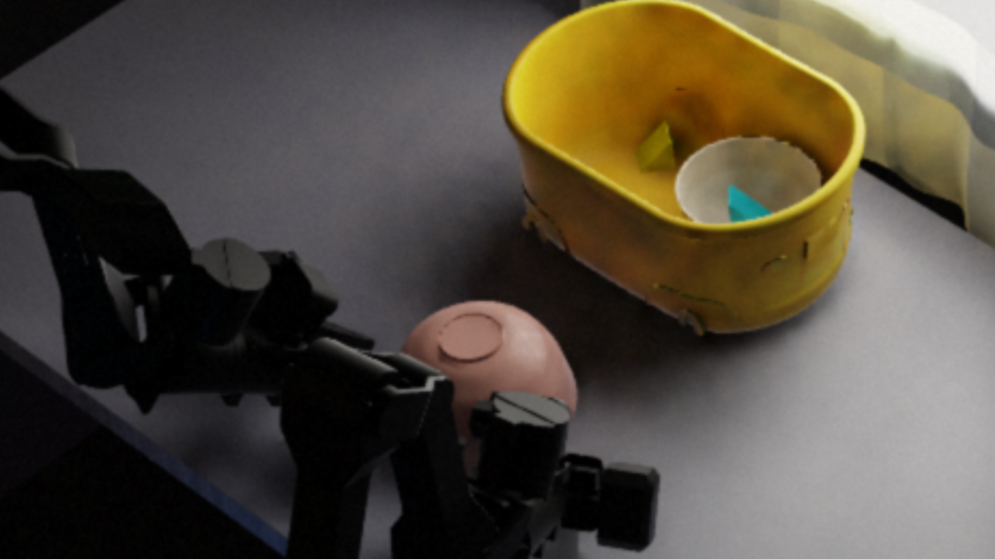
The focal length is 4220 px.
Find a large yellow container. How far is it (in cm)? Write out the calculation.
Location: (637, 69)
Endpoints: (511, 65), (846, 252)
Apparent size = sqrt((846 - 511)^2 + (252 - 65)^2) = 384 px
Real size ≈ 31.0 cm
Distance from the camera = focal length * real size / apparent size = 4220 * 31.0 / 384 = 340.7 cm
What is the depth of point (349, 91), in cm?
360.4
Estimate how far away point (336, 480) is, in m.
2.814
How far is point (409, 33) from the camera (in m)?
3.656
